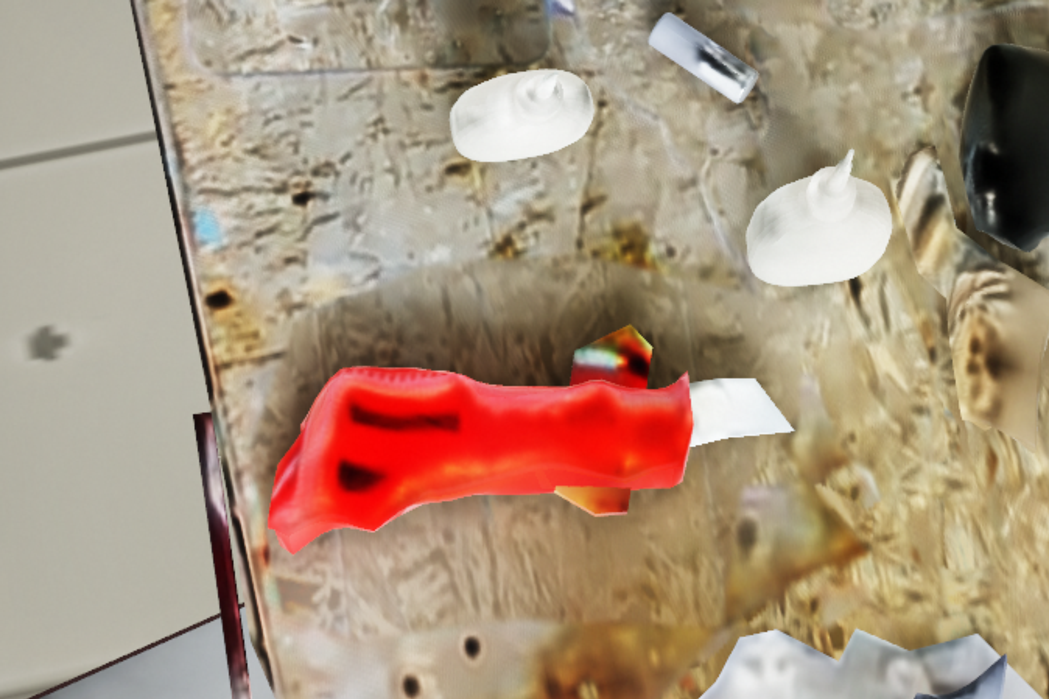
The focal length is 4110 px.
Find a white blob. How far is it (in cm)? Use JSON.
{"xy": [805, 238], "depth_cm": 144.1}
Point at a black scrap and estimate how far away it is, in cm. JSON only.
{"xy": [1043, 122], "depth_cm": 148.9}
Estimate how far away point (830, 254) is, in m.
1.454
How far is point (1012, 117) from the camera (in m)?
1.486
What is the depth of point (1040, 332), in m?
1.485
